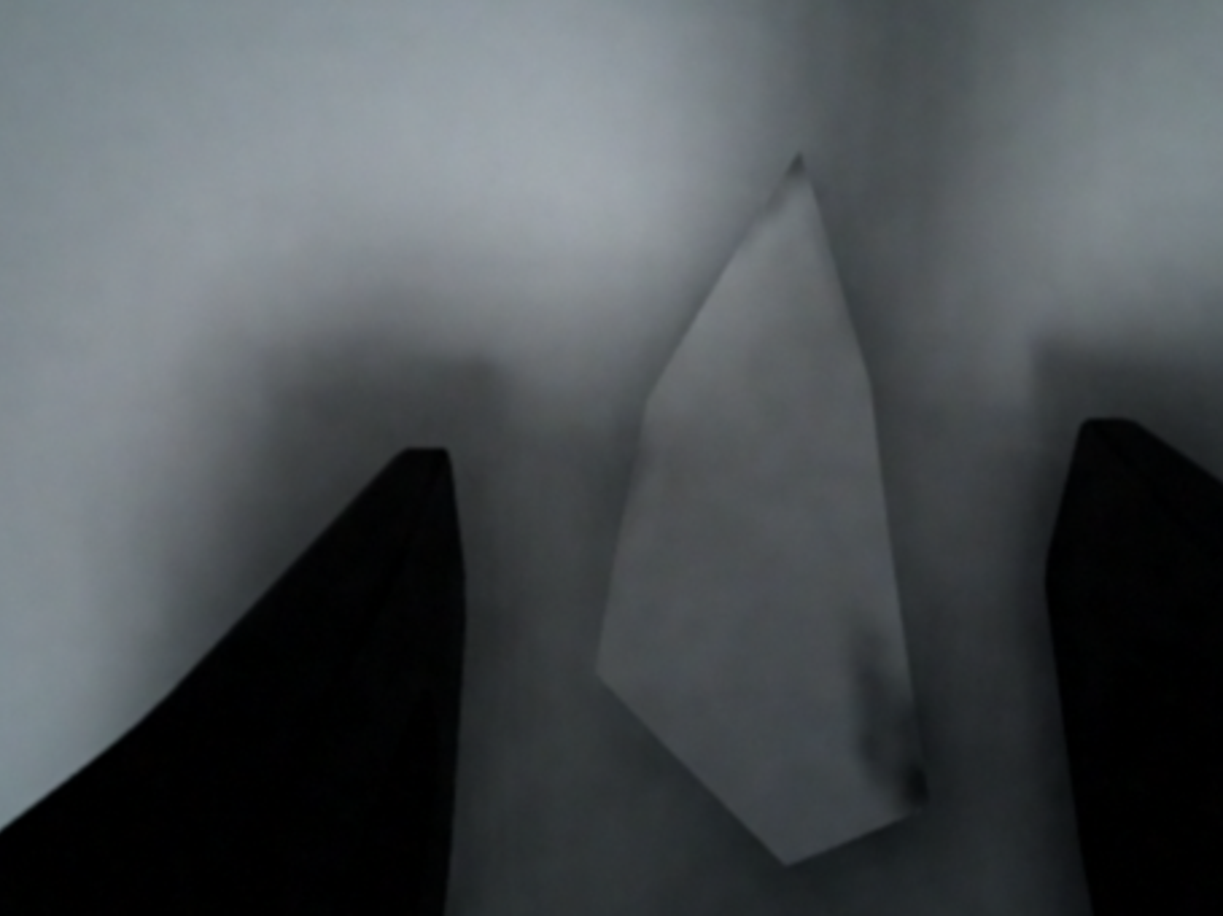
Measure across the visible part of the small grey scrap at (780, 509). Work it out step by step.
Real size ≈ 1.9 cm
Opposite edges: (619, 532), (883, 495)
Size in the image = √((883 - 619)² + (532 - 495)²) = 267 px
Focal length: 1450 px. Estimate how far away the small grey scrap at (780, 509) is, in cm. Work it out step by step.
Distance from the camera = focal length × real size / size in the image = 1450 × 1.9 / 267 = 10.3 cm
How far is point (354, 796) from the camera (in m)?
0.06
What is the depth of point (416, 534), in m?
0.08
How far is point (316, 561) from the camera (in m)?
0.07
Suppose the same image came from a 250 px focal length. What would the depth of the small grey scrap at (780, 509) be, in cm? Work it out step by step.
Distance from the camera = focal length × real size / size in the image = 250 × 1.9 / 267 = 1.8 cm
